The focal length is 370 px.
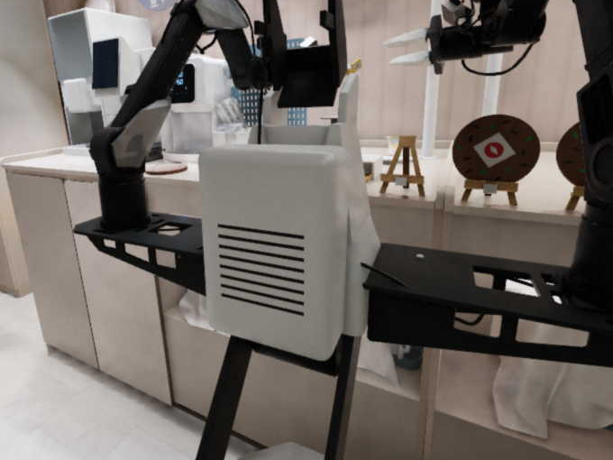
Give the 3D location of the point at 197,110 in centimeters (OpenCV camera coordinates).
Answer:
(-39.5, -43.3, 123.8)

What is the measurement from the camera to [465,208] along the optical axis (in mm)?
750

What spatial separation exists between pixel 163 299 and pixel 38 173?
72.0 centimetres

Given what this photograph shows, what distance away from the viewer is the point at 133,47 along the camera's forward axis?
1.494 meters

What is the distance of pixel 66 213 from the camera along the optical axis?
1246mm

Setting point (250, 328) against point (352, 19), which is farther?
point (352, 19)

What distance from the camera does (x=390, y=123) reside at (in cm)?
140.8

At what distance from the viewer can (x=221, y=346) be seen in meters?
1.168

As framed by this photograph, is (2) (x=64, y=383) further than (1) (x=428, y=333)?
Yes

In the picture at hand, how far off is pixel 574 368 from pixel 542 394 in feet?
0.280

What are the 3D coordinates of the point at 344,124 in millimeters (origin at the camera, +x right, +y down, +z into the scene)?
(43, -129, 447)

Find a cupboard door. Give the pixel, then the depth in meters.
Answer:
[66,311], 1.461 meters

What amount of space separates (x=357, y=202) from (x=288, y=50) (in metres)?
0.229

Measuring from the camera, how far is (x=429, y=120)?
1159 mm

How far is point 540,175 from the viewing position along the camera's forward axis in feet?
3.188

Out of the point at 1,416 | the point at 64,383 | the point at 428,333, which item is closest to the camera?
the point at 428,333

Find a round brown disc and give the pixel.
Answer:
[498,147]

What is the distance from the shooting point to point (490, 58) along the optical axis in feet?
3.446

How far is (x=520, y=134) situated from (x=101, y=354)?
158.5 centimetres
